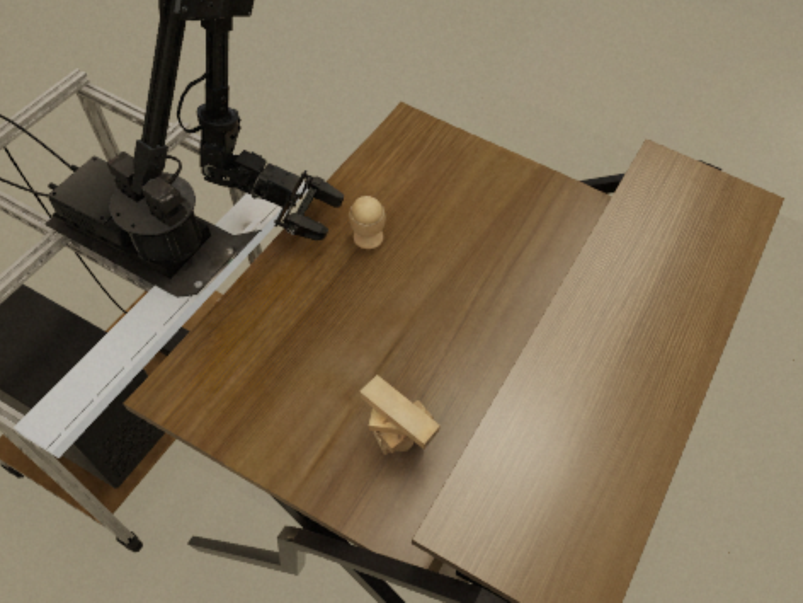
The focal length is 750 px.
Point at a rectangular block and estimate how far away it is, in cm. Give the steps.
Location: (431, 428)
Edges: (367, 385), (433, 438)
Size in the image = √((433 - 367)² + (438 - 385)²) = 85 px
Real size ≈ 9.7 cm
Depth = focal length × real size / size in the image = 750 × 9.7 / 85 = 85.6 cm
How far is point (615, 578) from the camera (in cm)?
71.0
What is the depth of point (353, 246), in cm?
106.1
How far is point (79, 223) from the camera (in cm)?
101.2
